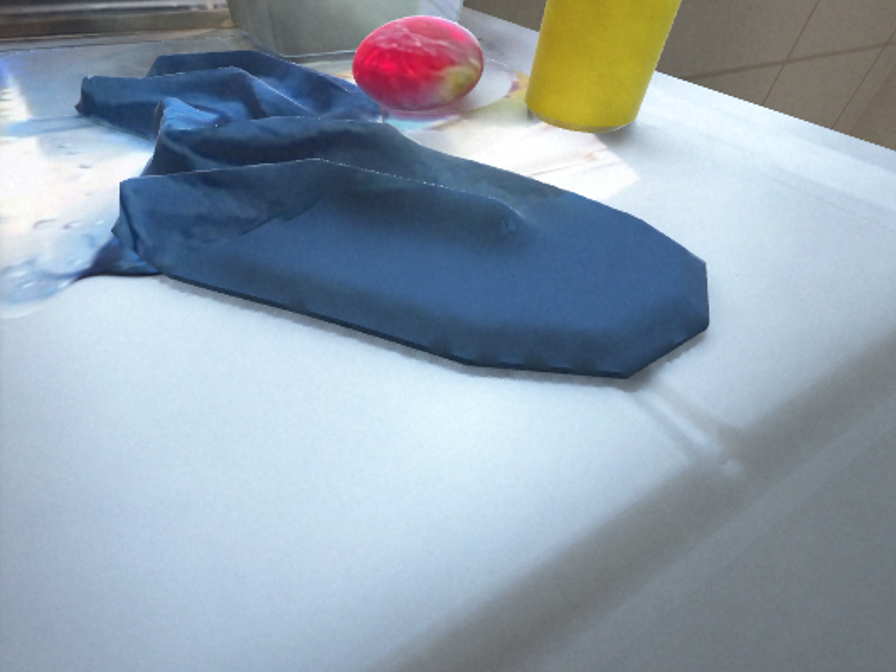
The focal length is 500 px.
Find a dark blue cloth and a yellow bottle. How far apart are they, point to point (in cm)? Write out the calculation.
Dark blue cloth: pixel (265, 169), depth ≈ 14.9 cm
Yellow bottle: pixel (600, 74), depth ≈ 21.2 cm
Offset across the image ≈ 14.1 cm
Depth offset = 21.2 − 14.9 = 6.3 cm
Distance = √(offset across the image² + depth offset²) = √(14.1² + 6.3²) = 15.4 cm
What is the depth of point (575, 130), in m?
0.23
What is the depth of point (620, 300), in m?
0.12
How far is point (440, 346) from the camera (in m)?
0.12
